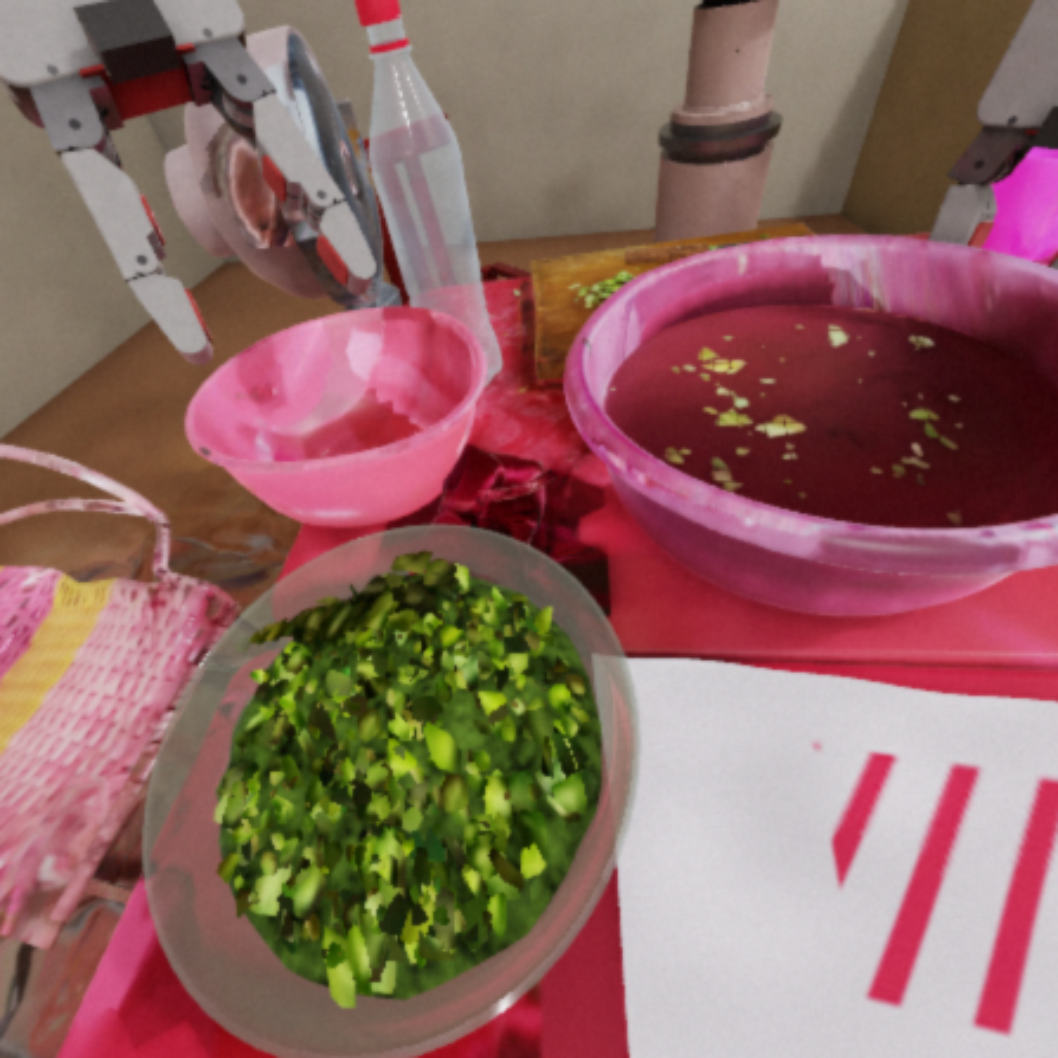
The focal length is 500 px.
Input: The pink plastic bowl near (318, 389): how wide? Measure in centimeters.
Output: 22.7
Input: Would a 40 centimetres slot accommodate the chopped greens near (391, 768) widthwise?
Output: Yes
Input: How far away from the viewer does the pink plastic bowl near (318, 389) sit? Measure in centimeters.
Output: 51.3
